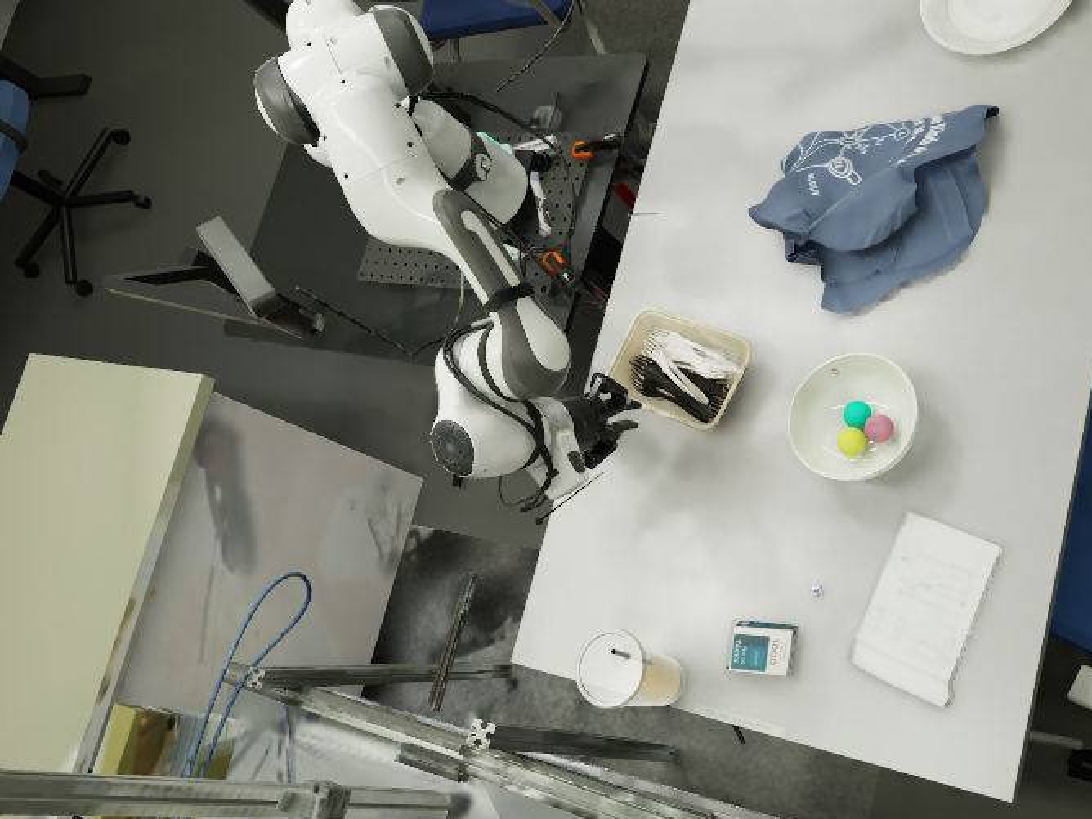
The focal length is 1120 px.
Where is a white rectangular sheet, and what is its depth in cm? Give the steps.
Position in the image: (917, 653)
Endpoints: (896, 686), (955, 528)
Apparent size = sqrt((955 - 896)**2 + (686 - 528)**2) = 169 px
Physical size ~ 21.8 cm
Depth = focal length * physical size / apparent size = 1120 * 21.8 / 169 = 144.5 cm
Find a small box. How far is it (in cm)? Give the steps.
Position in the image: (749, 656)
Endpoints: (729, 644), (795, 651)
Apparent size = sqrt((795 - 729)**2 + (651 - 644)**2) = 66 px
Physical size ~ 9.4 cm
Depth = focal length * physical size / apparent size = 1120 * 9.4 / 66 = 159.5 cm
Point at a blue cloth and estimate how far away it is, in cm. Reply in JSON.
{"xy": [916, 224], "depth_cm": 158.9}
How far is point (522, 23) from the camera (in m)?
2.575
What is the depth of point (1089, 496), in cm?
165.7
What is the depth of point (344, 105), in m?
1.257
